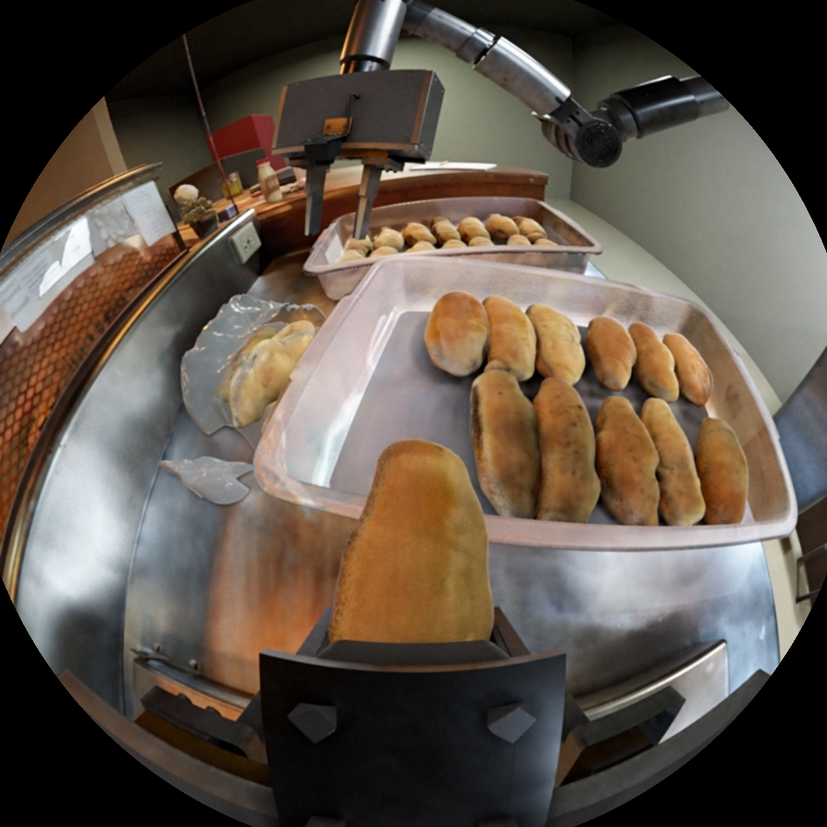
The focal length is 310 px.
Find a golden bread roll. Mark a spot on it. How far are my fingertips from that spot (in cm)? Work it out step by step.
Where the fingertips would meet: pixel (413, 627), depth ~ 9.9 cm
Golden bread roll: pixel (505, 445), depth ~ 23.9 cm
Forward = object depth - fingertip depth = 23.9 - 9.9 = 14.0 cm
Right of the fingertips ~ 7.5 cm
Down from the fingertips ~ -5.8 cm
Total distance = sqrt(forward**2 + right**2 + down**2) = sqrt(14.0**2 + 7.5**2 + (-5.8)**2) = 16.9 cm
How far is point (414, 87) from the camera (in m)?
0.143
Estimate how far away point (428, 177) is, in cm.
57.2
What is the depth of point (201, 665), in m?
0.172
